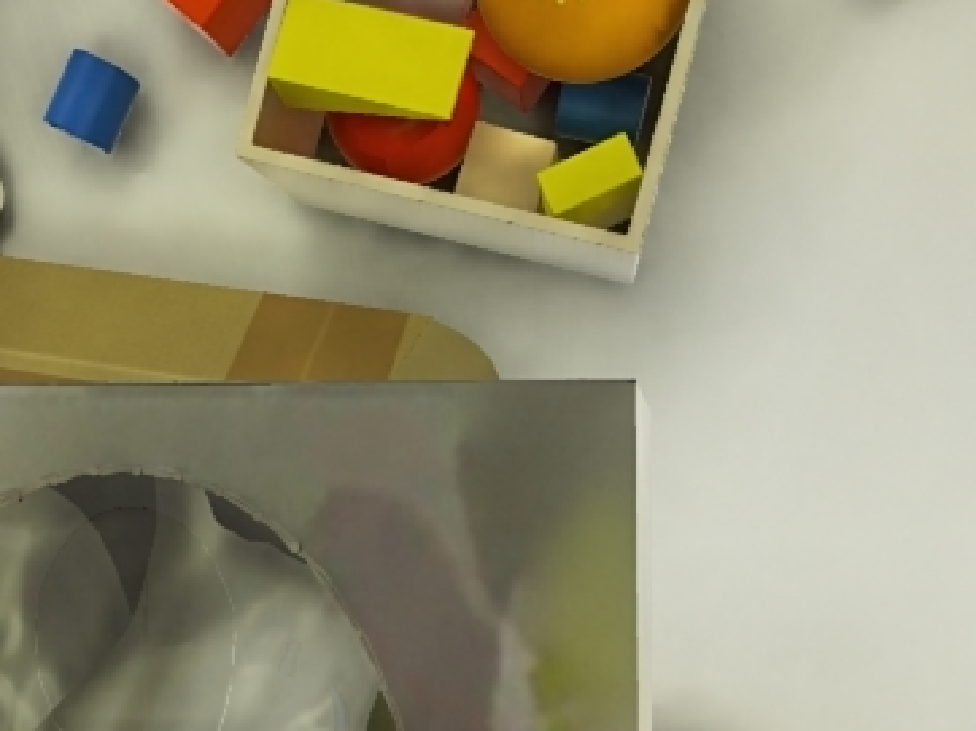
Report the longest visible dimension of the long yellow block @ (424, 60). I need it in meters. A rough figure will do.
0.06 meters
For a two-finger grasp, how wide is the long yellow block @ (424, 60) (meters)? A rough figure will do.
0.03 meters
